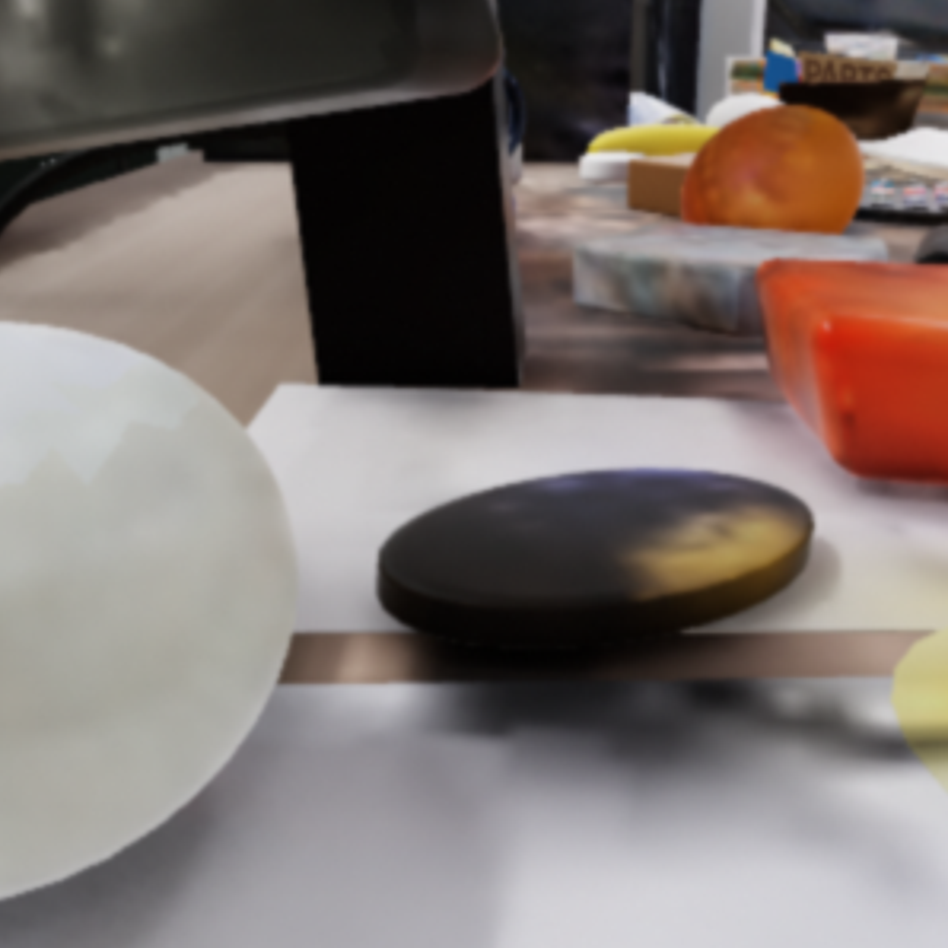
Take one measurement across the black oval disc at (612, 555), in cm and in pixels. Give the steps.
Real size ≈ 7.7 cm
Endpoints: (376, 577), (814, 538)
Size in the image = √((814 − 376)² + (577 − 538)²) = 440 px
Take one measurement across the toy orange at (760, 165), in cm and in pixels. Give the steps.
Real size ≈ 7.0 cm
Endpoints: (694, 161), (864, 173)
Size in the image = √((864 − 694)² + (173 − 161)²) = 170 px
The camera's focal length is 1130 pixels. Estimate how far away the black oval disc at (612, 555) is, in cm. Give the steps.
Depth = focal length × real size / size in the image = 1130 × 7.7 / 440 = 19.8 cm
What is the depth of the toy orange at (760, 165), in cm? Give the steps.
Depth = focal length × real size / size in the image = 1130 × 7.0 / 170 = 46.5 cm
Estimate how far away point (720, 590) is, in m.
0.19
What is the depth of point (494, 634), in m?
0.18
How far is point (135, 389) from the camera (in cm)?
12.3
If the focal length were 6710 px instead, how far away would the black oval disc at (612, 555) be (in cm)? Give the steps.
Depth = focal length × real size / size in the image = 6710 × 7.7 / 440 = 117.4 cm
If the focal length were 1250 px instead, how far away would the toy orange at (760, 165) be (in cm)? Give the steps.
Depth = focal length × real size / size in the image = 1250 × 7.0 / 170 = 51.5 cm
